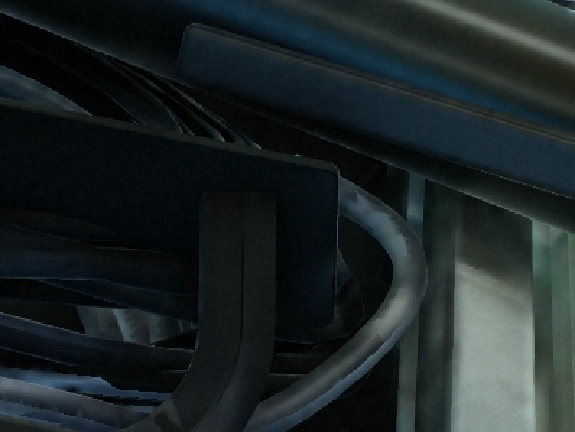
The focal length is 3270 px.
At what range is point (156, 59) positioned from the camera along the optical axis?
58.1cm

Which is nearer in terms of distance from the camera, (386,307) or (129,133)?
(129,133)

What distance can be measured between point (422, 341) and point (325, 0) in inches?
2.42

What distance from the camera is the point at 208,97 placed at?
672 mm

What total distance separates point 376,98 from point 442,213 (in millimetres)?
35

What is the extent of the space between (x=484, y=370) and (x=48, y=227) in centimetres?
7.6

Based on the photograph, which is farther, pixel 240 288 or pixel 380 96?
pixel 380 96

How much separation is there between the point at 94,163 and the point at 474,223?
9.2cm

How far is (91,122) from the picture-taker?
0.507m

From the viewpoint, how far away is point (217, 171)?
0.518m

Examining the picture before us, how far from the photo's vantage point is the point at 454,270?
565 mm

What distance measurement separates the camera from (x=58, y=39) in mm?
622

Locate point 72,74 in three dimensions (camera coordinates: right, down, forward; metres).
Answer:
(-0.041, -0.027, 0.620)

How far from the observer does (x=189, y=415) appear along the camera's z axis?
51.2 centimetres

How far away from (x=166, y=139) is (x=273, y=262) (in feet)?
0.090

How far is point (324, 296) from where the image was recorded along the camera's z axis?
1.804 ft

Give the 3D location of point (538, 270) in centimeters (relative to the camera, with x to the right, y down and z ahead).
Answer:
(4.6, 1.0, 60.2)

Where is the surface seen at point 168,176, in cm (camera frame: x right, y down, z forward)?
(-1.9, -0.6, 51.9)

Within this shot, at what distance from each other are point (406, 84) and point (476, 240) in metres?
0.031

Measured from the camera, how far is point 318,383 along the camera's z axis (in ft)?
1.820

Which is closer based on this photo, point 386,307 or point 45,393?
point 45,393
